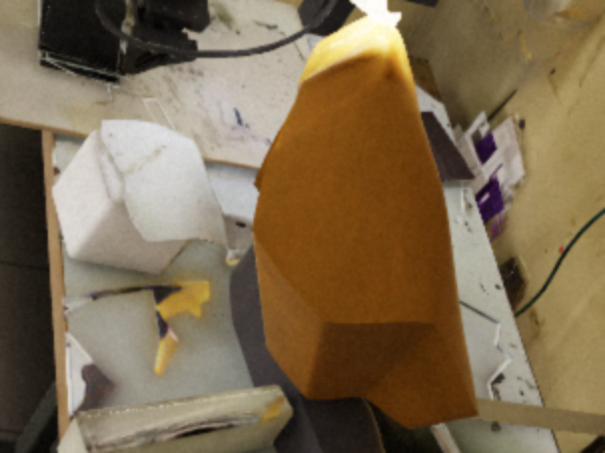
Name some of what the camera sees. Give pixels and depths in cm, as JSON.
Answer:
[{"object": "long beige block", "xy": [188, 434], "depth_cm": 107.0}, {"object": "ruler", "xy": [540, 418], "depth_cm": 133.8}, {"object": "white block", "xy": [94, 184], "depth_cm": 116.7}]

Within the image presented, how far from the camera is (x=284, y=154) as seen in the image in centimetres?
108.4

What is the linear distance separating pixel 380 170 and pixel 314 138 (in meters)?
0.057

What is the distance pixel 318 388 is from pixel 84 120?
13.81 inches

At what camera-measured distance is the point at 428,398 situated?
1.136m

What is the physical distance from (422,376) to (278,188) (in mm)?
194

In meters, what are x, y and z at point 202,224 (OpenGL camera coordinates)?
(-0.082, 0.002, -1.164)

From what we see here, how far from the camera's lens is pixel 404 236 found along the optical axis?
1093mm

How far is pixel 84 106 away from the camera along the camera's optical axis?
4.272 feet

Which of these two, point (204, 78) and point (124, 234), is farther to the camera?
point (204, 78)

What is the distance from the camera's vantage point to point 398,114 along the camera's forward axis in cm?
113.5

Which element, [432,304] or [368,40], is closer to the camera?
[432,304]

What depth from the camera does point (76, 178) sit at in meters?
1.195

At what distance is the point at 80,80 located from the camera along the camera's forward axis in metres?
1.324

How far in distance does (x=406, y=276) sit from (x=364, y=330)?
5.7cm

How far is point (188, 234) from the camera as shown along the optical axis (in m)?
1.147

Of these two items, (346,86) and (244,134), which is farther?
(244,134)

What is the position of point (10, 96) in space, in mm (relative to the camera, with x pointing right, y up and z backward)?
(-264, 118, -1265)
